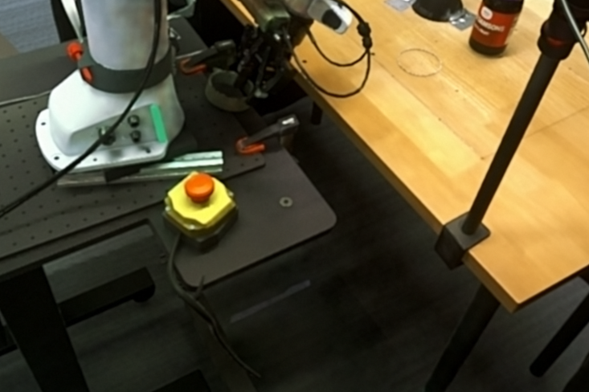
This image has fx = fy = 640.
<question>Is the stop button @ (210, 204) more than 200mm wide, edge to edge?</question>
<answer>no</answer>
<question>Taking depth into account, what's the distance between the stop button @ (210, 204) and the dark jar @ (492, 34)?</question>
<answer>roughly 634mm</answer>
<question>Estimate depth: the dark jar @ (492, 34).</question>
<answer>roughly 1149mm</answer>
